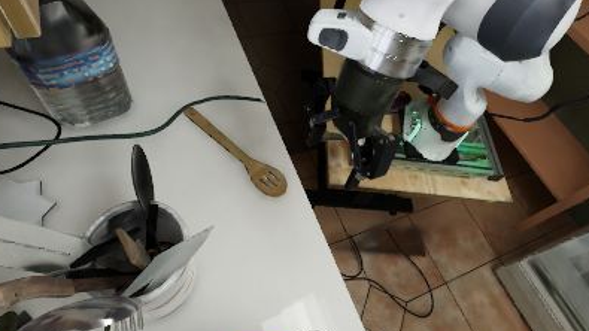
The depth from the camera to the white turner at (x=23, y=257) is 423 mm.
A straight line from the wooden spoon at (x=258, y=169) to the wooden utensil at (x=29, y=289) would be 481 mm long.
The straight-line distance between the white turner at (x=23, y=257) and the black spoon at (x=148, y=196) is 153 mm.
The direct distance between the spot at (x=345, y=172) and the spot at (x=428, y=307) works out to 996 mm.
